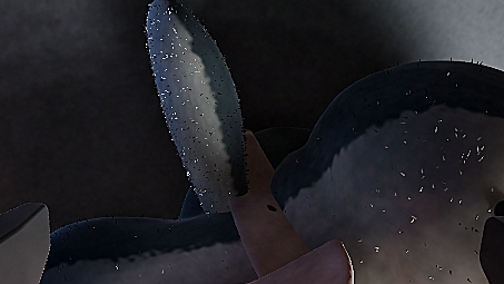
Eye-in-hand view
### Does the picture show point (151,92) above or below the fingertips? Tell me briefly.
Point (151,92) appears above the fingertips in the picture.

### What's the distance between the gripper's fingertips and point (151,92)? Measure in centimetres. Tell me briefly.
Something like 10.8 centimeters.

